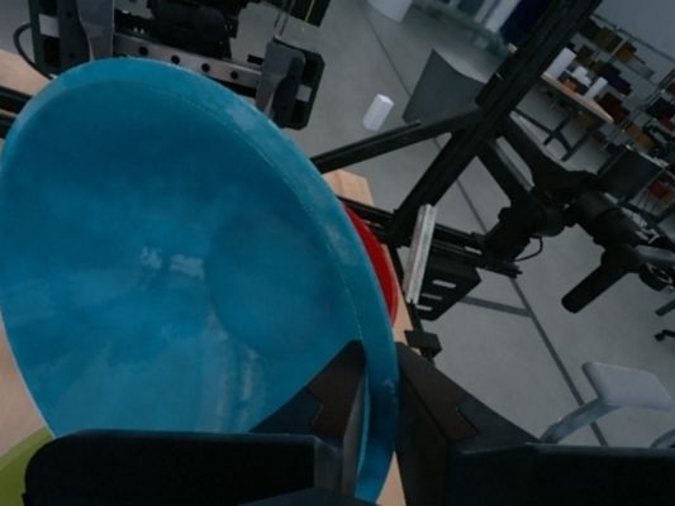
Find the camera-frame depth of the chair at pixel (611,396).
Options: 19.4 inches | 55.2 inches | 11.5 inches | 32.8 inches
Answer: 32.8 inches
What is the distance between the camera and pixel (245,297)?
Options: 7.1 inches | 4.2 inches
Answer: 7.1 inches
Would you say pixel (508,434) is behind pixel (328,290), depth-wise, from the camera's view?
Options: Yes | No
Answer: No
